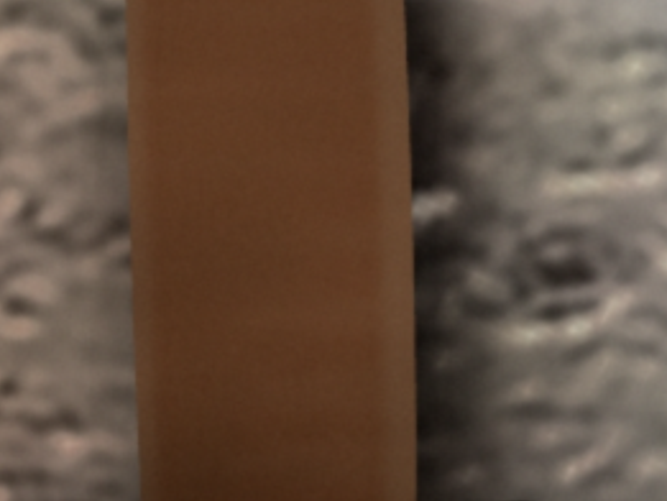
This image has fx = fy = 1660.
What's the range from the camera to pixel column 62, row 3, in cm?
13.1 cm
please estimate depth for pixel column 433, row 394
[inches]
5.6 in
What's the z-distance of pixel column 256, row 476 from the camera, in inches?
5.0 in
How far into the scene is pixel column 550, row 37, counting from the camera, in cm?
13.4 cm
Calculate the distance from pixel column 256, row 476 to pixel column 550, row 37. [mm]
42 mm
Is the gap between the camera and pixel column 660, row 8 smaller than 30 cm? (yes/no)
yes
